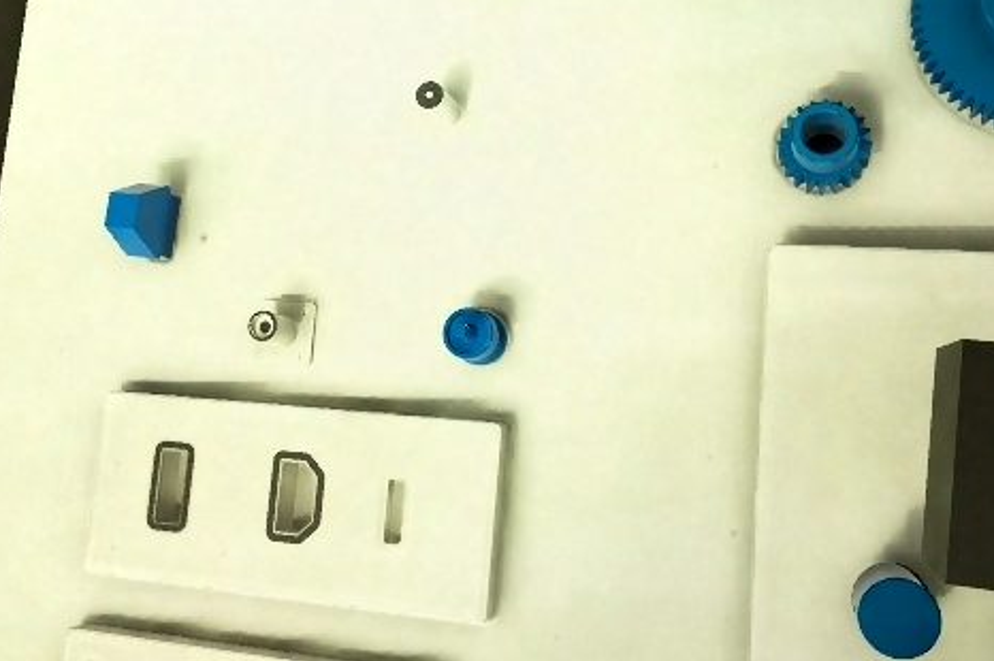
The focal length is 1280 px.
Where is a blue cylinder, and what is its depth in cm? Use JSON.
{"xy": [892, 623], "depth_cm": 25.7}
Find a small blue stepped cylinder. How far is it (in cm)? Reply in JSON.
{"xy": [483, 333], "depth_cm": 32.9}
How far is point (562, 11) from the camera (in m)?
0.353
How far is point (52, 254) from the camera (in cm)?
38.6
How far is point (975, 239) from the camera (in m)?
0.312
